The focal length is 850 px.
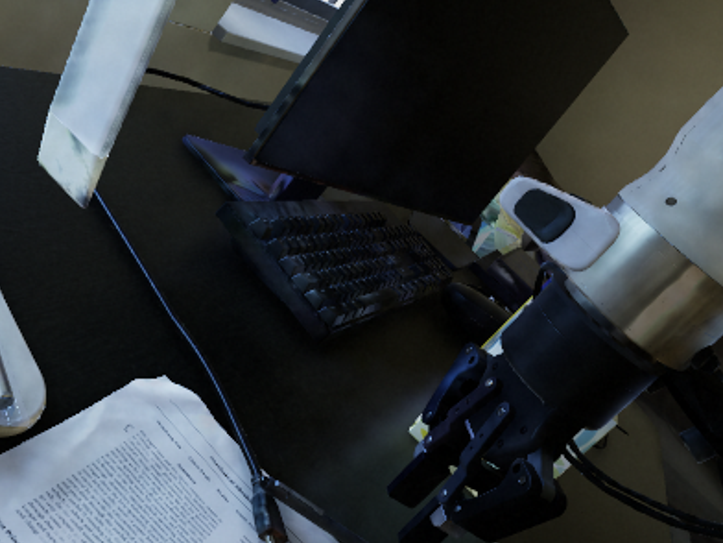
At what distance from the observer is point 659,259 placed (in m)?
0.416

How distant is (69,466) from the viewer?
418mm

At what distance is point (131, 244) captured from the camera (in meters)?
0.638

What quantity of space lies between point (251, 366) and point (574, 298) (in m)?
0.274

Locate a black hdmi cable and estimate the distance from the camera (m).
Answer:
(260, 503), 0.488 m

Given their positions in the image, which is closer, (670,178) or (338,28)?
(670,178)

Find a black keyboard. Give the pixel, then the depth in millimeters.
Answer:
(321, 270), 790 millimeters

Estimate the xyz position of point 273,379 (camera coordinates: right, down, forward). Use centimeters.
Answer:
(-6.7, 8.2, 64.4)

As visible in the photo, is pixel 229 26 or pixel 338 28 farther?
pixel 229 26

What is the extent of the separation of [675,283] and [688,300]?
0.034ft

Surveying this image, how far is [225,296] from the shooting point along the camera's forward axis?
69.7 cm

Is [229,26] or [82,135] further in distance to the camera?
[229,26]

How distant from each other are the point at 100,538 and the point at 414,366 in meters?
0.503

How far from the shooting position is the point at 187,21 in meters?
1.166

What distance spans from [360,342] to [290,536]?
33.2 cm

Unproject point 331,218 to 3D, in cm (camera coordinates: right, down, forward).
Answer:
(-3.3, -5.6, 90.0)

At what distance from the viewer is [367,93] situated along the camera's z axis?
730mm

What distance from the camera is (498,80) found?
89.9cm

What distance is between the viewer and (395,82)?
0.751m
